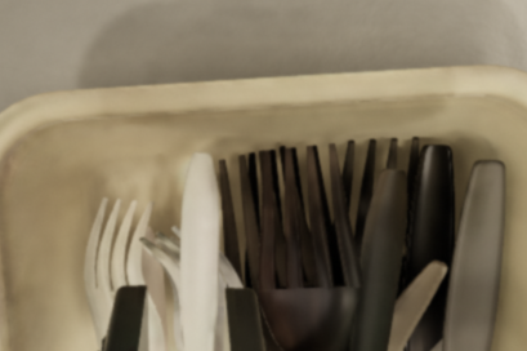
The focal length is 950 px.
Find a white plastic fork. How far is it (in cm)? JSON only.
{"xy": [101, 315], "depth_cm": 27.7}
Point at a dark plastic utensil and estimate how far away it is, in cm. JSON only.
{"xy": [374, 338], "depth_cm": 25.7}
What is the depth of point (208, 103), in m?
0.224
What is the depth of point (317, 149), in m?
0.273
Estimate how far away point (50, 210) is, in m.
0.259
